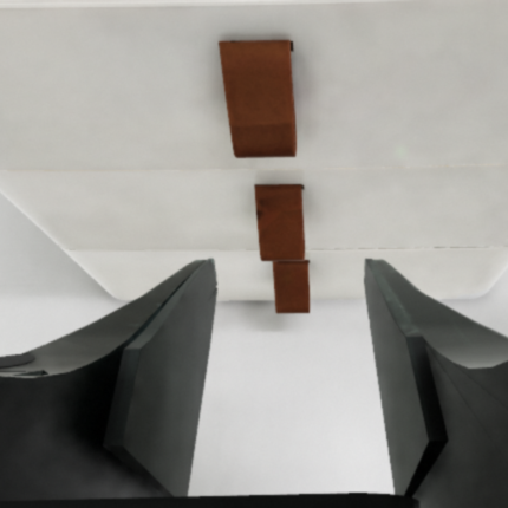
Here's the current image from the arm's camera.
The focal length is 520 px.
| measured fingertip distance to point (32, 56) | 96 millimetres |
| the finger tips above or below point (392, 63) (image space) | below |
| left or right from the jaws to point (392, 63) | right |
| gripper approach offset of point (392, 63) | 53 millimetres |
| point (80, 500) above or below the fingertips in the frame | below |
